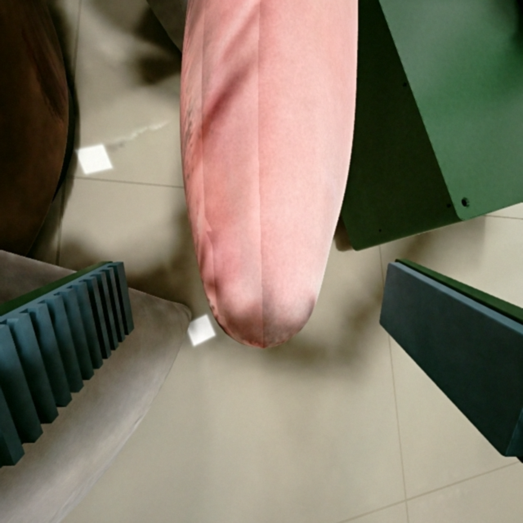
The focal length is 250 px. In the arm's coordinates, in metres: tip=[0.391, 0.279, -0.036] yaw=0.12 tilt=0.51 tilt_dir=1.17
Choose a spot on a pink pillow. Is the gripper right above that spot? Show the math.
Pink pillow: at (245, 154)
Going straight down, the gripper lands at: (231, 296)
Gap right in the image ≈ -0.005 m, ignoring height (the point only appears right of the landing spot because of the viewpoint)
Gap up in the image ≈ 0.047 m
Image right, in the arm's axes = (cos(yaw), sin(yaw)) = (cos(0.12), sin(0.12)) = (0.993, 0.120)
Image up, in the arm's axes = (-sin(yaw), cos(yaw)) = (-0.120, 0.993)
Move = gap right · image right + gap up · image up = -0.005 · (0.993, 0.120) + 0.047 · (-0.120, 0.993) = (-0.011, 0.046) m
Goal = tip + move = (0.391, 0.279) + (-0.011, 0.046) = (0.380, 0.325) m
Length of the move = √((-0.011)² + 0.046²) = 0.047 m
Lined up (within 0.02 m)? 0.047 ≥ 0.02, so no
